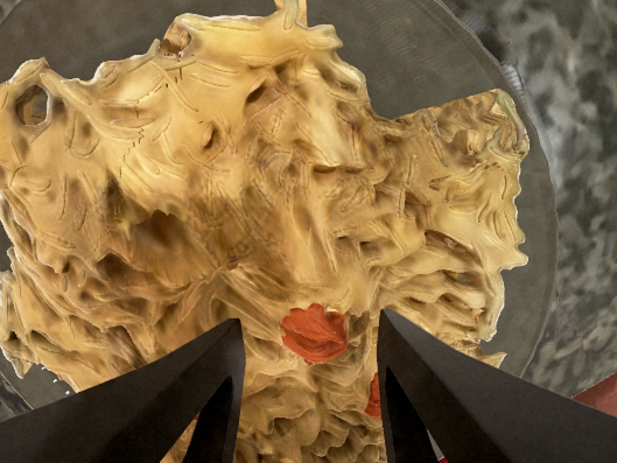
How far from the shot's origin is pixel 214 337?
0.07 meters

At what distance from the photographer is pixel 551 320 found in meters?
0.14

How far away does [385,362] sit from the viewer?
0.259 ft

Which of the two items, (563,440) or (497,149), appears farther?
(497,149)

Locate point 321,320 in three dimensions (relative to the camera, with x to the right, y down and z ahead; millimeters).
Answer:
(3, 20, 87)

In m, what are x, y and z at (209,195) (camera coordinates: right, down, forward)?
(-0.022, -0.008, 0.085)

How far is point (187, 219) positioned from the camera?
0.08m

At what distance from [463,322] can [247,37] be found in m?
0.10

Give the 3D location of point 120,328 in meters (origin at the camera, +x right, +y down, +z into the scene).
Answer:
(-0.057, 0.029, 0.105)

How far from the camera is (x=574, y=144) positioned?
4.40 inches

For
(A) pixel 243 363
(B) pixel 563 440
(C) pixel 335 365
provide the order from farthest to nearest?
(C) pixel 335 365
(A) pixel 243 363
(B) pixel 563 440

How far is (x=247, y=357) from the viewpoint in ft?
0.36

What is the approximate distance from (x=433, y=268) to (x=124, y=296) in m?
0.09

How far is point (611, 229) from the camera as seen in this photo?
123 millimetres

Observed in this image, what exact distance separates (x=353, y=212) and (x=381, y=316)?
0.091 ft

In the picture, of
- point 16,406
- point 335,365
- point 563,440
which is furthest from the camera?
point 16,406

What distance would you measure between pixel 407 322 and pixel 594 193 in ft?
0.34

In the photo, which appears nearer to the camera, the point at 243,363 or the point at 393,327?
the point at 393,327

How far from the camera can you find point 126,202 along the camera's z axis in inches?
3.33

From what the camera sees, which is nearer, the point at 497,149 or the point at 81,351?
the point at 497,149

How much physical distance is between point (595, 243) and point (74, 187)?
182 mm

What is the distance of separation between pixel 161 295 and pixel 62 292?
3.2 cm

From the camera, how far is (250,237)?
84 mm
